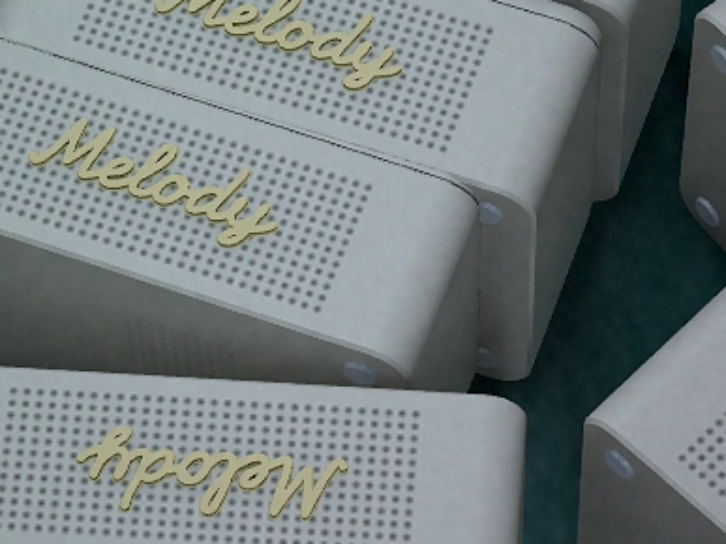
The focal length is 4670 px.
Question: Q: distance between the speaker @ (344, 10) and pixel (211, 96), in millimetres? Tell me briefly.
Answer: Best guess: 39 mm.

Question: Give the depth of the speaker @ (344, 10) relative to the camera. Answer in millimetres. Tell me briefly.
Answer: Roughly 1097 mm.

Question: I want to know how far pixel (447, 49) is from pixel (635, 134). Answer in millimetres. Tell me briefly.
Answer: Roughly 97 mm.

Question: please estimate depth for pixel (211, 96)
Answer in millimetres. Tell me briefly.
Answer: Somewhere near 1087 mm.

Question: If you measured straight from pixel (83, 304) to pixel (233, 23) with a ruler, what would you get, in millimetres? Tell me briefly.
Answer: Just about 75 mm.

